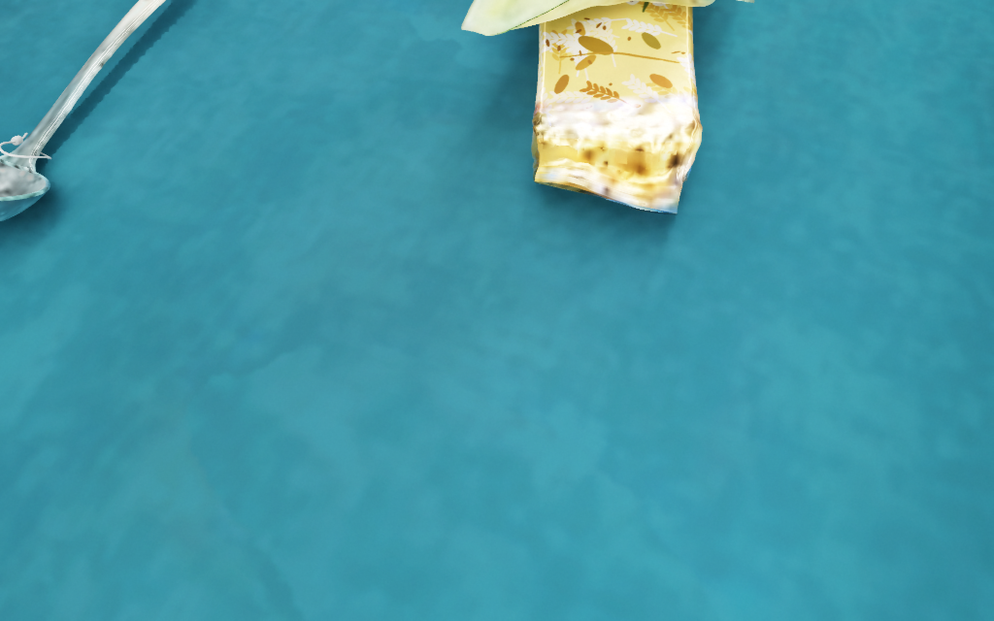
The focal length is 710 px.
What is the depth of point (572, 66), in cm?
25.2
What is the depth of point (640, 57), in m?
0.25
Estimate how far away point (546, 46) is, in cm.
25.9
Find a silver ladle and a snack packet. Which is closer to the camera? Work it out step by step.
Silver ladle: pixel (16, 173), depth ≈ 30.3 cm
Snack packet: pixel (622, 91), depth ≈ 24.2 cm
Compare the depths: 24.2 < 30.3
Closer to the camera: snack packet
